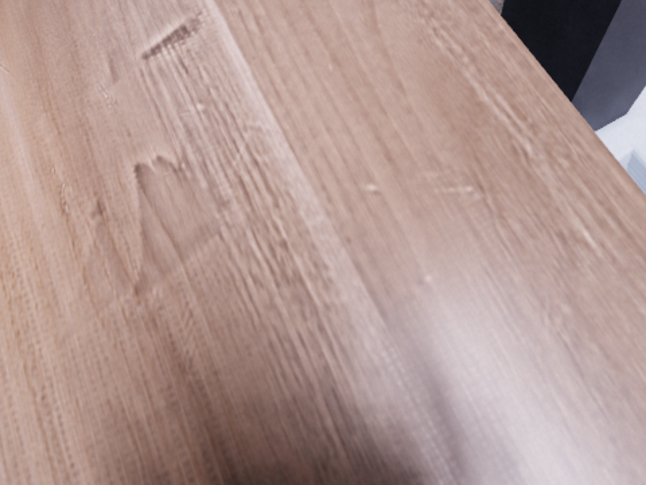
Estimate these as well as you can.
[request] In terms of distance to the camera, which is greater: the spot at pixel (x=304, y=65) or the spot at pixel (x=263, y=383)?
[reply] Between the spot at pixel (x=304, y=65) and the spot at pixel (x=263, y=383), the more distant from the lens is the spot at pixel (x=304, y=65).
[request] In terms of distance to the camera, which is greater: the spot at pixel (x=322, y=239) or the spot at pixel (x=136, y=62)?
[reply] Between the spot at pixel (x=322, y=239) and the spot at pixel (x=136, y=62), the more distant from the lens is the spot at pixel (x=136, y=62).
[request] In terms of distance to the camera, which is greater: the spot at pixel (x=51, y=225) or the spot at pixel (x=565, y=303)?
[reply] Between the spot at pixel (x=51, y=225) and the spot at pixel (x=565, y=303), the more distant from the lens is the spot at pixel (x=51, y=225).
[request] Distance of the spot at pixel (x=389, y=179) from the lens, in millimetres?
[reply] In camera coordinates, the spot at pixel (x=389, y=179) has a depth of 207 mm.
